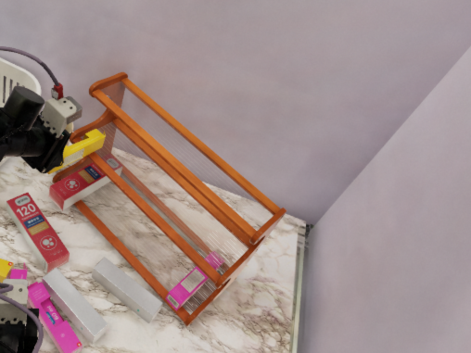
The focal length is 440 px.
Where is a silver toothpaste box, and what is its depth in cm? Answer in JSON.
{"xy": [81, 308], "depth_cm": 91.7}
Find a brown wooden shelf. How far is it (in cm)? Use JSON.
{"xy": [157, 200], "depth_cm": 100.9}
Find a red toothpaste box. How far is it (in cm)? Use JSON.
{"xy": [54, 258], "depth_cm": 98.0}
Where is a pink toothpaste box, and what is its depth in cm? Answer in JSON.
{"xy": [68, 336], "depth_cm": 88.4}
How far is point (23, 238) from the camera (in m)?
1.038
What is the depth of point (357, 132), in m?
1.045
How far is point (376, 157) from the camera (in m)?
1.065
